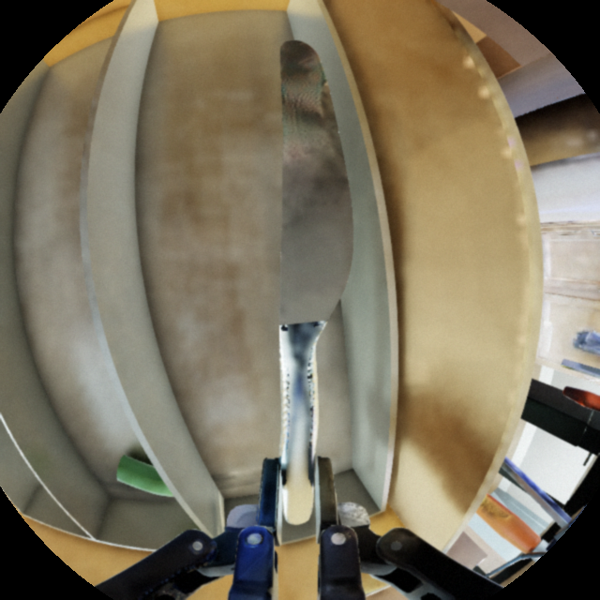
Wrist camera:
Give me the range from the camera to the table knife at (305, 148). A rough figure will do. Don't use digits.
Six centimetres
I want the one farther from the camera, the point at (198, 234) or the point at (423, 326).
The point at (198, 234)
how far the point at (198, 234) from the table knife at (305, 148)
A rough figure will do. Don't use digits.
Eight centimetres
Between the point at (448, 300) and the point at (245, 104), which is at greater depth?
The point at (245, 104)
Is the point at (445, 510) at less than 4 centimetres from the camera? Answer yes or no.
No
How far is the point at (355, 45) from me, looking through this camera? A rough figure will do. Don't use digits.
Seven centimetres
